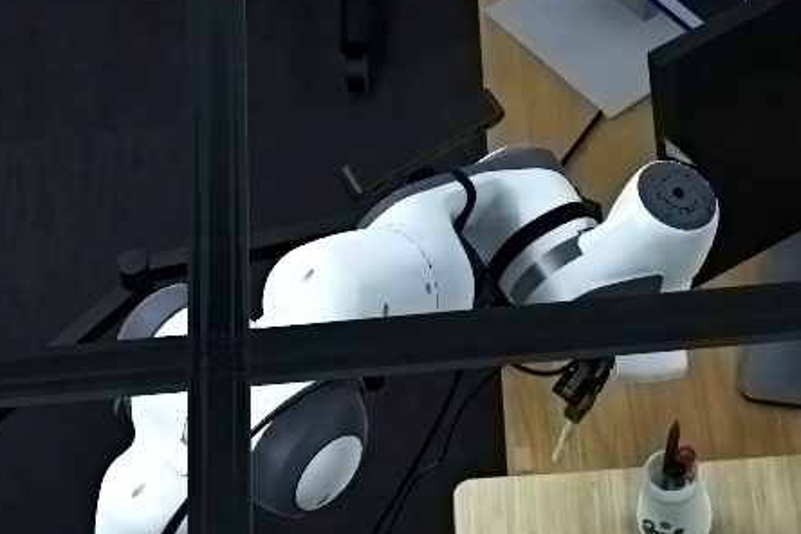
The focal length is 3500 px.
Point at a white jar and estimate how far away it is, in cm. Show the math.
Pixel: (664, 531)
Edges: (639, 503), (710, 503)
Apparent size = 710 - 639 = 71 px
True size ≈ 6.6 cm
Distance from the camera = focal length * true size / apparent size = 3500 * 6.6 / 71 = 325.4 cm
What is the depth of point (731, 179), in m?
3.27
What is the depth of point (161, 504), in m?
2.64
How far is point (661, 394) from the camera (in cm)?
354.3
